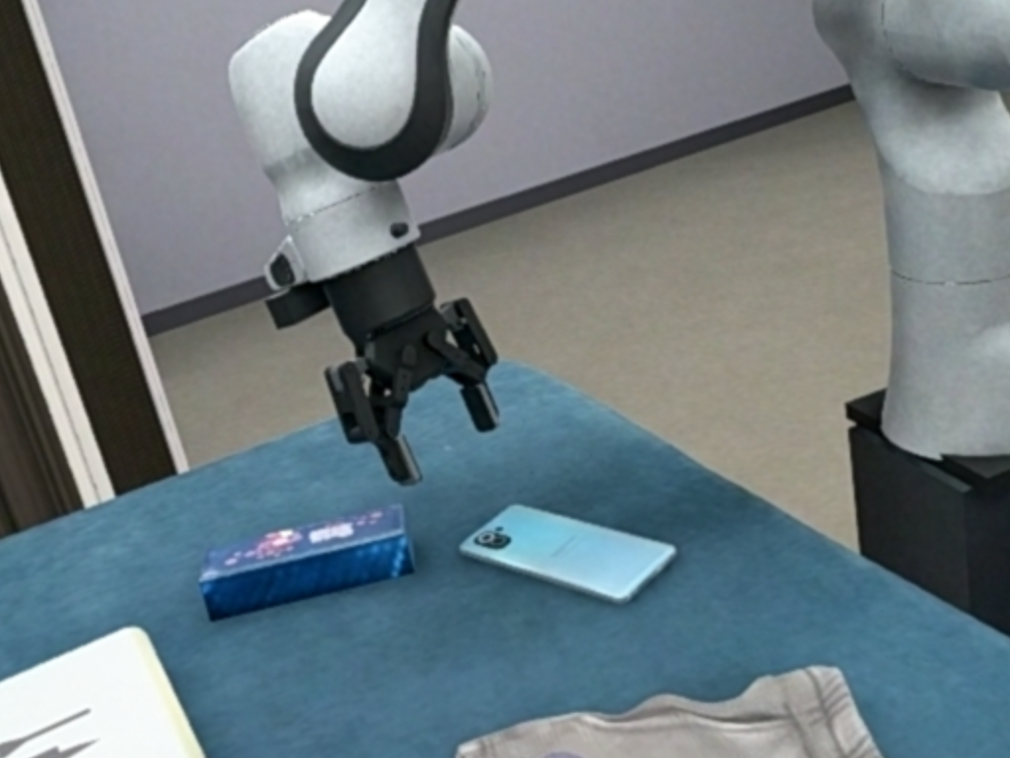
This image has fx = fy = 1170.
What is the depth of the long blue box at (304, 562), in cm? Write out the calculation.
Physical size: about 16.4 cm
Edge pixels: (201, 587), (411, 537)
Apparent size = sqrt((411 - 201)^2 + (587 - 537)^2) = 216 px
Distance = focal length * physical size / apparent size = 1170 * 16.4 / 216 = 88.8 cm
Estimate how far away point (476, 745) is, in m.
0.698
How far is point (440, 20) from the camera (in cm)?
69.8
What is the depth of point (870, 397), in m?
1.006
